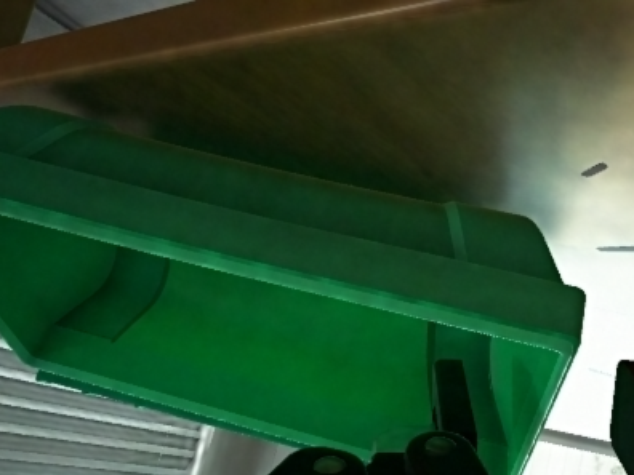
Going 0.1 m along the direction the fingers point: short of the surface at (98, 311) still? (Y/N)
N
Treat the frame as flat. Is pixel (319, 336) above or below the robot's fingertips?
above
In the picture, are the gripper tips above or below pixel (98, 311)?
below
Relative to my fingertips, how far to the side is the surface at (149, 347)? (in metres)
left by 0.10
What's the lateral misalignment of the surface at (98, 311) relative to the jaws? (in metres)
left by 0.12
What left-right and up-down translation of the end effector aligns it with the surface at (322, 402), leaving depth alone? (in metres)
left by 0.05, then down by 0.01
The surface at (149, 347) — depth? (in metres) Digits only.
0.19
